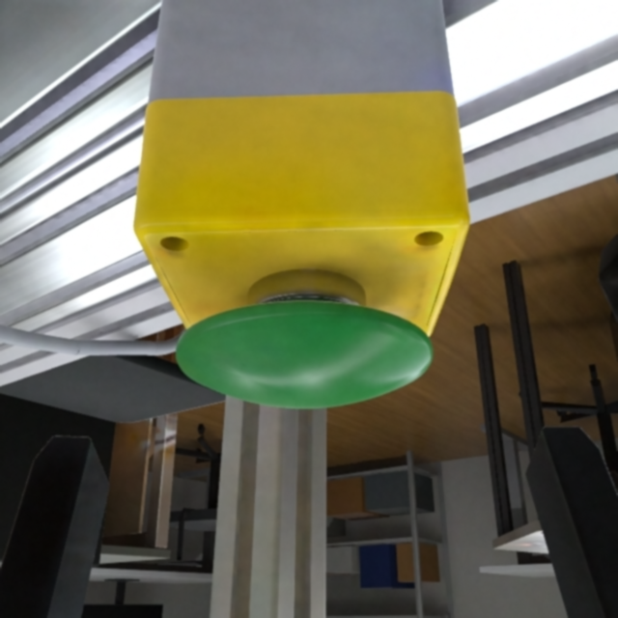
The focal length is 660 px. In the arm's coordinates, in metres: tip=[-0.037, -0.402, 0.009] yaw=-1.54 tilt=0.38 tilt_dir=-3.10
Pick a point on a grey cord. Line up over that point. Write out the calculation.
Grey cord: pixel (70, 348)
Going straight down, the gripper lands at: (319, 349)
Gap right in the picture ~ -0.122 m
Gap up in the picture ~ -0.183 m
Picture right, in the arm's axes = (cos(yaw), sin(yaw)) = (cos(-1.54), sin(-1.54)) = (0.031, -1.000)
Picture up, in the arm's axes = (-sin(yaw), cos(yaw)) = (1.000, 0.031)
Move = gap right * picture right + gap up * picture up = -0.122 * (0.031, -1.000) + (-0.183) * (1.000, 0.031) = (-0.187, 0.116) m
New position = tip + move = (-0.037, -0.402) + (-0.187, 0.116) = (-0.224, -0.286) m
Length of the move = sqrt((-0.187)**2 + 0.116**2) = 0.220 m
Lined up before moving (within 0.02 m)? 0.220 >= 0.02, so no
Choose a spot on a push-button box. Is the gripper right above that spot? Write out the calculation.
Push-button box: pixel (329, 138)
Going straight down, the gripper lands at: (319, 349)
Gap right in the picture ~ 0.002 m
Gap up in the picture ~ 0.014 m
Picture right, in the arm's axes = (cos(yaw), sin(yaw)) = (cos(-1.54), sin(-1.54)) = (0.031, -1.000)
Picture up, in the arm's axes = (-sin(yaw), cos(yaw)) = (1.000, 0.031)
Move = gap right * picture right + gap up * picture up = 0.002 * (0.031, -1.000) + 0.014 * (1.000, 0.031) = (0.014, -0.002) m
New position = tip + move = (-0.037, -0.402) + (0.014, -0.002) = (-0.023, -0.404) m
Length of the move = sqrt(0.014**2 + (-0.002)**2) = 0.014 m
Lined up (within 0.02 m)? 0.014 < 0.02, so yes
